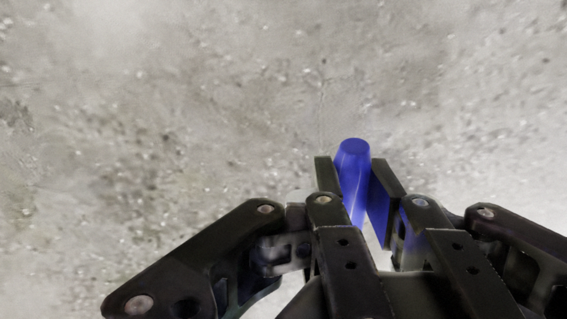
line length point (553, 186) to point (498, 31) (cm) = 10.9
line length point (373, 130) to point (0, 172) (cm) = 25.0
line length point (276, 16) to point (288, 119) (cm) = 5.9
depth reading for point (0, 172) (cm) = 27.6
